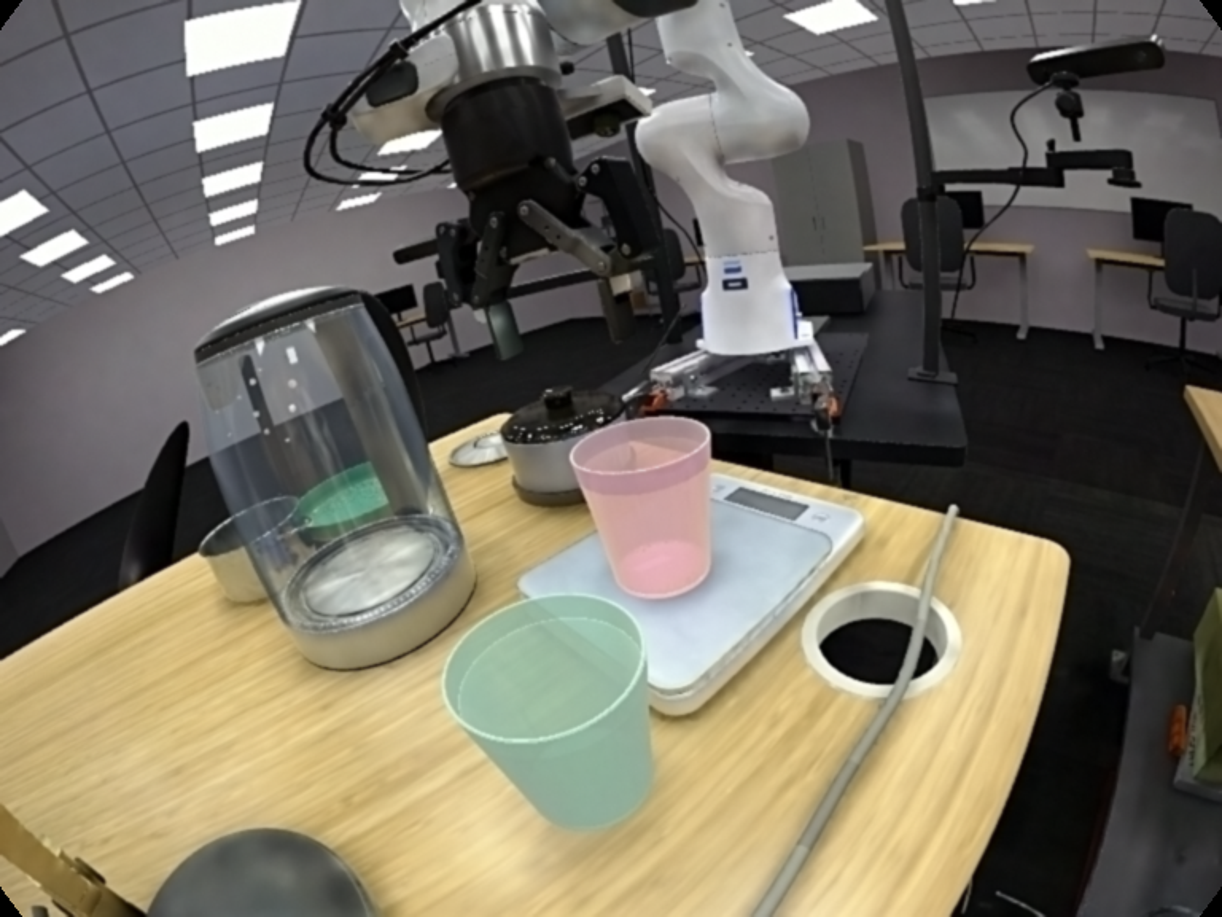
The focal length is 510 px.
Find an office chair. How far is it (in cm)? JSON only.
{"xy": [161, 494], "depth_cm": 64.6}
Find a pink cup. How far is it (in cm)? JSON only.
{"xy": [624, 484], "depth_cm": 24.2}
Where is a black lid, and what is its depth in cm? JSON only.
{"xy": [552, 422], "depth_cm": 44.6}
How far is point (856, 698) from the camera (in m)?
0.21
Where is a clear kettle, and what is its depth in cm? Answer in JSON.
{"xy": [314, 534], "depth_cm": 25.9}
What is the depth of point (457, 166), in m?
0.26
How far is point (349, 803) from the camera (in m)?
0.20
